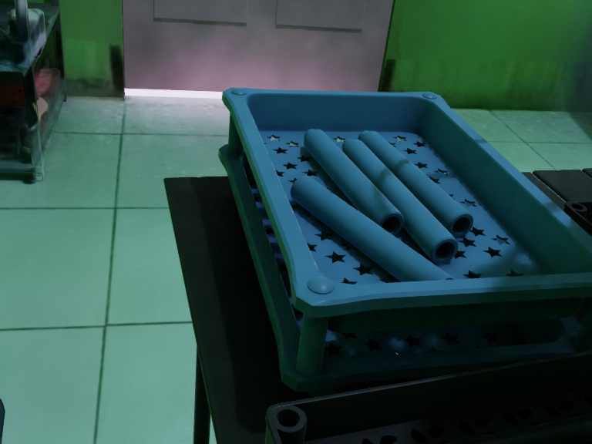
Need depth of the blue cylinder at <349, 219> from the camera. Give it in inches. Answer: 15.8 inches
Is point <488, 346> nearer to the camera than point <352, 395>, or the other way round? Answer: point <352, 395>
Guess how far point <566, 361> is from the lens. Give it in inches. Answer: 12.9 inches
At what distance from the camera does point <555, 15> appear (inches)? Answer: 86.7 inches
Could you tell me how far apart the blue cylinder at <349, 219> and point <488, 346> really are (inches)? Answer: 4.8 inches
